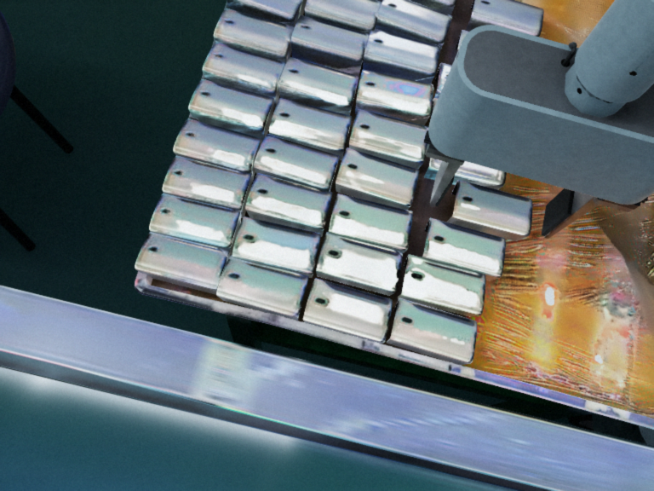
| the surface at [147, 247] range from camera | 51.7 centimeters |
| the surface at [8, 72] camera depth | 96.4 centimeters |
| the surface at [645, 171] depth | 40.5 centimeters |
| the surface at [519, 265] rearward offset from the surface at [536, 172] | 13.1 centimeters |
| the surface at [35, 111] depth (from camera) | 121.9 centimeters |
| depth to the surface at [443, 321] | 51.9 centimeters |
